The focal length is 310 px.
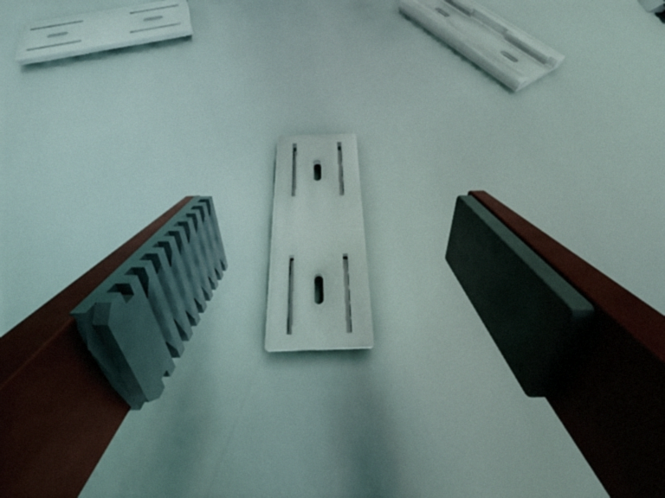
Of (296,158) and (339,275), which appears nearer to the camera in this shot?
(339,275)

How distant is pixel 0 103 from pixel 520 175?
29.9 cm

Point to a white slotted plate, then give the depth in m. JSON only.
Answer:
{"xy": [331, 224], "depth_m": 0.136}

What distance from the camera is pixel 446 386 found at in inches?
4.51

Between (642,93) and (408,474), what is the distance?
24.4 centimetres

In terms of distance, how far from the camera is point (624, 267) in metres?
0.13

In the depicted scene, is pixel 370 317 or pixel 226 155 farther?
pixel 226 155

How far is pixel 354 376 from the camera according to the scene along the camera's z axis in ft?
0.38

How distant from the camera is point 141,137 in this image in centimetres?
17.0

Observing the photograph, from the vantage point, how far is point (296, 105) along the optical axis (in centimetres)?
18.0

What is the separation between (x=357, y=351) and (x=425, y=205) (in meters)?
0.08

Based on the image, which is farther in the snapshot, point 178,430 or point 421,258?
point 421,258

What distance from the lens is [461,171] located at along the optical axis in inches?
6.22

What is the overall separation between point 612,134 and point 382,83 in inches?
5.14

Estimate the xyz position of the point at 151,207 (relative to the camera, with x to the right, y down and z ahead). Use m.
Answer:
(-0.088, -0.021, 0.150)

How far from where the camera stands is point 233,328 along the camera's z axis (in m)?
0.12

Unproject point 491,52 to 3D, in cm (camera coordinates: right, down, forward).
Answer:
(9.8, -12.1, 18.8)

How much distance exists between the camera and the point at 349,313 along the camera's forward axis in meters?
0.12
